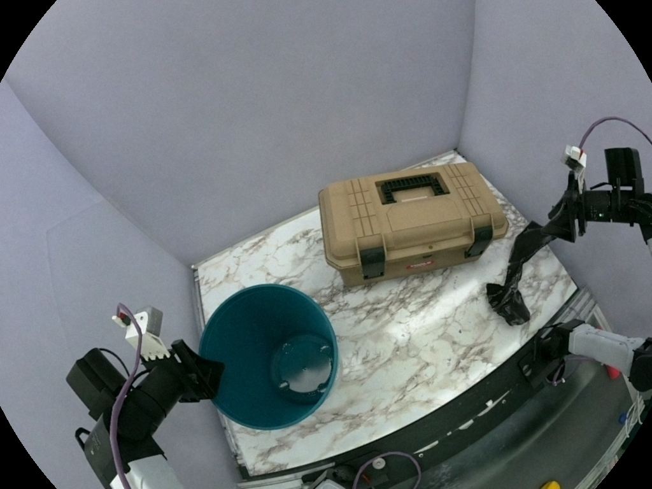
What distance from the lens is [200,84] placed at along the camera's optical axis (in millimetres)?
428

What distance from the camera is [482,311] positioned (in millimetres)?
564

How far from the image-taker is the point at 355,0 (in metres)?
0.381

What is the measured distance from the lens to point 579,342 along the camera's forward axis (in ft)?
1.005

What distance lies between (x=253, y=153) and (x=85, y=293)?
0.544 m

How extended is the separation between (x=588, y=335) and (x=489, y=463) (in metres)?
0.377

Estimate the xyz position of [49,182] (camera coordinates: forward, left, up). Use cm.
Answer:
(30.1, 62.0, 13.9)

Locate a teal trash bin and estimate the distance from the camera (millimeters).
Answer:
[269, 323], 534 millimeters

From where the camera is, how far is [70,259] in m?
0.328

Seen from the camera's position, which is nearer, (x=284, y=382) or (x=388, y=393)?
(x=388, y=393)

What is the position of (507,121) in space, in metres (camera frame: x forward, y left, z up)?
(0.605, -0.597, 0.406)

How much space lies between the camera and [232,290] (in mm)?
743

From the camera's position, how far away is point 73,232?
357mm

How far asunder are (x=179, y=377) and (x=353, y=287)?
49.8cm

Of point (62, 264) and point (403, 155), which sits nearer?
point (62, 264)

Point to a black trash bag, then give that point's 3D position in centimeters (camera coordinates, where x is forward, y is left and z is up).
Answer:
[527,246], at (56.6, -58.7, -0.6)

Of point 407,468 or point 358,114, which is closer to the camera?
point 407,468

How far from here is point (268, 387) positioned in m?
0.530

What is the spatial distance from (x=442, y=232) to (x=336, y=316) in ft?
1.130

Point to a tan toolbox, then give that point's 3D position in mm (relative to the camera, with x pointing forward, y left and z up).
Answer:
[398, 230], at (495, -147, 28)
